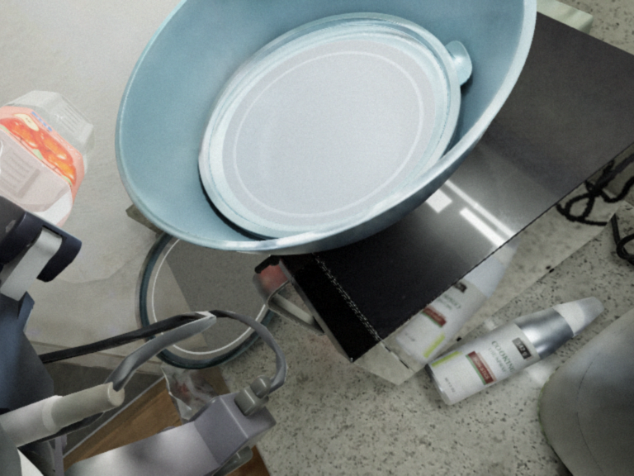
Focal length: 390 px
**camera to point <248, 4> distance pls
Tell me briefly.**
The camera's distance to point <248, 4> comes out to 36.6 cm.

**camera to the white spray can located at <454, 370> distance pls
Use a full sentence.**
The camera's distance to the white spray can located at <454, 370> comes out to 48.2 cm.

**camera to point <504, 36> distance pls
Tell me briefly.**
The camera's distance to point <504, 36> comes out to 25.4 cm.

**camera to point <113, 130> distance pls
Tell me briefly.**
The camera's distance to point <113, 130> comes out to 59.1 cm.

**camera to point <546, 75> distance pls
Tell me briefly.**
The camera's distance to point <546, 75> comes out to 34.1 cm.

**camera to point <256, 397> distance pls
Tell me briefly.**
The camera's distance to point <256, 397> comes out to 16.1 cm.

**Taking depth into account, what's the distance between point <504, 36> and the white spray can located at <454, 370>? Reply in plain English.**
Straight-line distance, point <504, 36> to the white spray can located at <454, 370>: 36.5 cm.

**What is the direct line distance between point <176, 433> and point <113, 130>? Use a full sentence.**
Taking depth into account, point <176, 433> and point <113, 130> are 57.0 cm apart.

